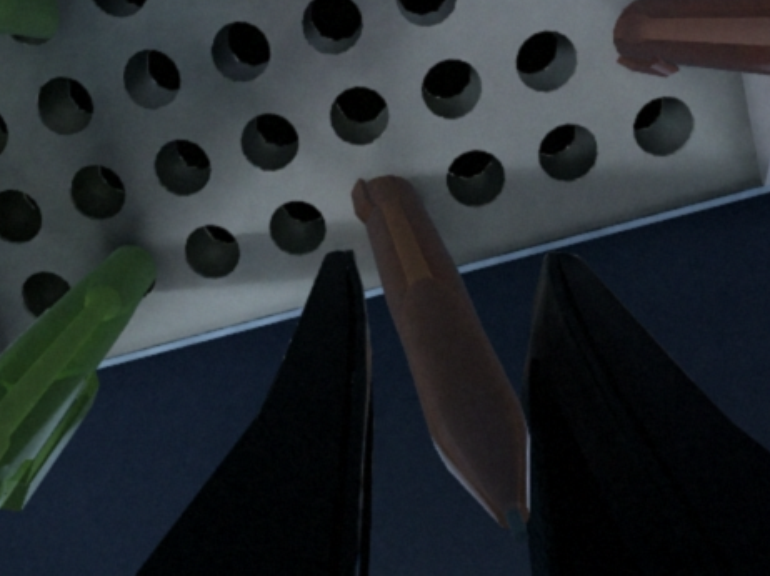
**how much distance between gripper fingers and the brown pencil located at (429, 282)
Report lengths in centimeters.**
1.0

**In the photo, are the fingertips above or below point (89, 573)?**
above

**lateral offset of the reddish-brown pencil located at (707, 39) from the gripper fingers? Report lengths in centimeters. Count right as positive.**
3.9

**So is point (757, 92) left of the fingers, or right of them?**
right

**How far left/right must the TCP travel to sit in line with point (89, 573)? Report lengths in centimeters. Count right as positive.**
-7.8

